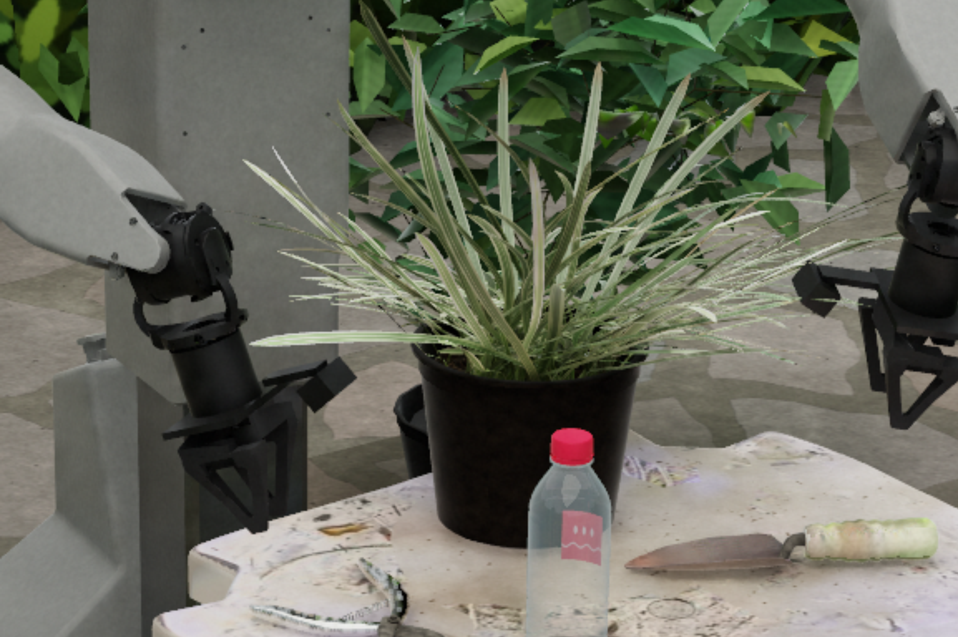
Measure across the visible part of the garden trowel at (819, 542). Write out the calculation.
Real span ~ 23.9 cm
Endpoints: (650, 551), (937, 537)
Span in pixels = sqrt((937 - 650)**2 + (551 - 537)**2) = 287 px
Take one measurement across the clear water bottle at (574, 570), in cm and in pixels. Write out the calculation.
Real span ~ 6.3 cm
Endpoints: (526, 569), (609, 572)
Span in pixels = sqrt((609 - 526)**2 + (572 - 569)**2) = 83 px
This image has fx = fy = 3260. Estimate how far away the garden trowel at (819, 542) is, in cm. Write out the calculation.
Distance from the camera = focal length * real span / span in pixels = 3260 * 23.9 / 287 = 271.5 cm
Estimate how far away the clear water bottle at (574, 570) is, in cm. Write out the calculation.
Distance from the camera = focal length * real span / span in pixels = 3260 * 6.3 / 83 = 247.4 cm
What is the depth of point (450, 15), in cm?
438.1
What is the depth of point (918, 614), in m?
2.630
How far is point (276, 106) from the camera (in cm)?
282.2
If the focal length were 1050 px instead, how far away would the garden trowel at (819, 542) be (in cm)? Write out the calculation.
Distance from the camera = focal length * real span / span in pixels = 1050 * 23.9 / 287 = 87.4 cm
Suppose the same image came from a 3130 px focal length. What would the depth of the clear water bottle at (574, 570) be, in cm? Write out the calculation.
Distance from the camera = focal length * real span / span in pixels = 3130 * 6.3 / 83 = 237.6 cm
